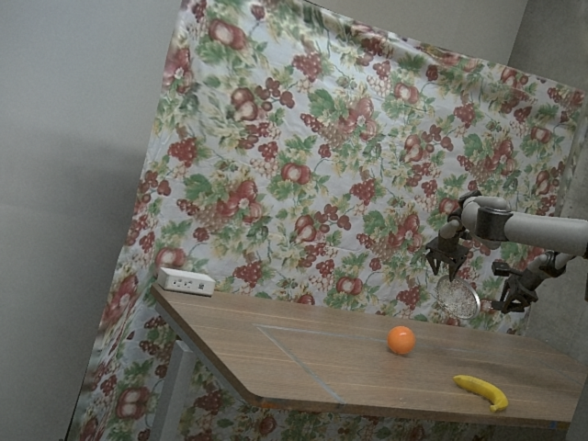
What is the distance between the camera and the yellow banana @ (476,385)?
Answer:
roughly 2.10 meters
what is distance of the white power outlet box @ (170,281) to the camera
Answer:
roughly 2.24 meters
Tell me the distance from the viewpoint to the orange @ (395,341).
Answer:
roughly 2.25 meters
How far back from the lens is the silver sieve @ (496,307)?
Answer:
roughly 2.30 meters
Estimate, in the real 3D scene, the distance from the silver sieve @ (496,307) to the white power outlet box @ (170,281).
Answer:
roughly 0.90 meters
